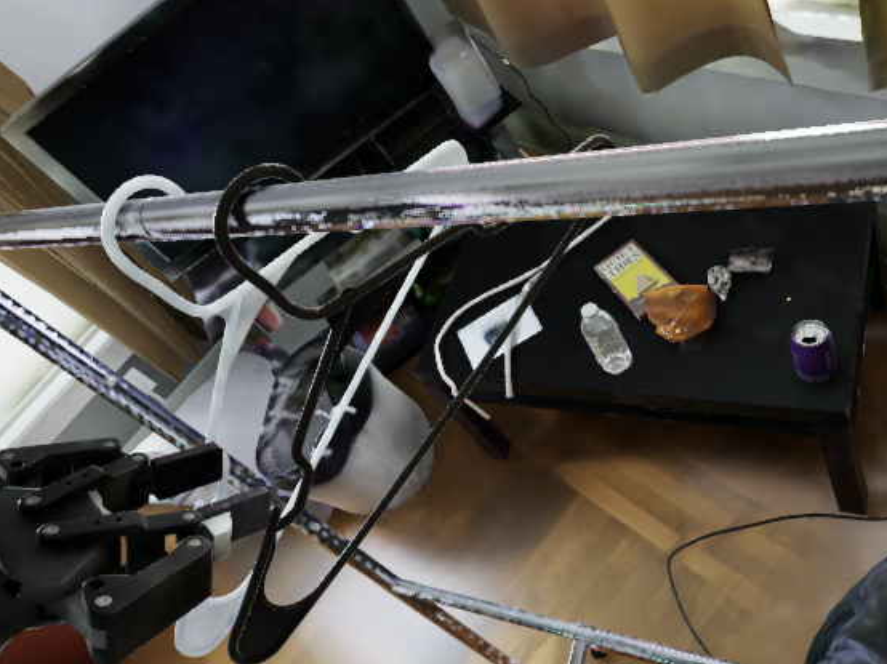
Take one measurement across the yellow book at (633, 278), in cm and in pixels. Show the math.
Physical size ≈ 10.8 cm
Opposite edges: (618, 294), (653, 259)
Apparent size = √((653 − 618)² + (294 − 259)²) = 49 px
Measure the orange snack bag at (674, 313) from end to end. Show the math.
Physical size ≈ 11.2 cm
Opposite edges: (650, 318), (708, 307)
Apparent size = √((708 − 650)² + (318 − 307)²) = 59 px
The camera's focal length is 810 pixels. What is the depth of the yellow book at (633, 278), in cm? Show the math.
Depth = focal length × physical size / apparent size = 810 × 10.8 / 49 = 178.5 cm
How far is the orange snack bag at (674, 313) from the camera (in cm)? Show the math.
Depth = focal length × physical size / apparent size = 810 × 11.2 / 59 = 153.8 cm
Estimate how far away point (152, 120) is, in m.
2.01
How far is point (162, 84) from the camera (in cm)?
195.8
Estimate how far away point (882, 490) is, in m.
1.69
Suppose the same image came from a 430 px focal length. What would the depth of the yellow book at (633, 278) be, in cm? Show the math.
Depth = focal length × physical size / apparent size = 430 × 10.8 / 49 = 94.8 cm
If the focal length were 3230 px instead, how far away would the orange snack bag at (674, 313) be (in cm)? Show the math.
Depth = focal length × physical size / apparent size = 3230 × 11.2 / 59 = 613.2 cm
